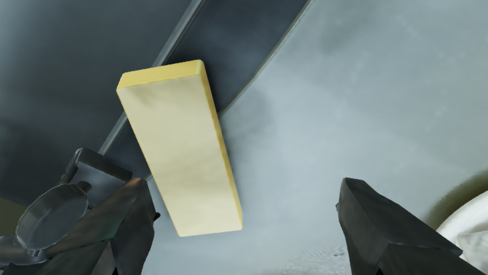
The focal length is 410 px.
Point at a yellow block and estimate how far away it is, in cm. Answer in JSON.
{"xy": [209, 206], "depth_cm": 16.8}
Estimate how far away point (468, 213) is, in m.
0.170
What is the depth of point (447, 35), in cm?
13.1
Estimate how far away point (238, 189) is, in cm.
17.8
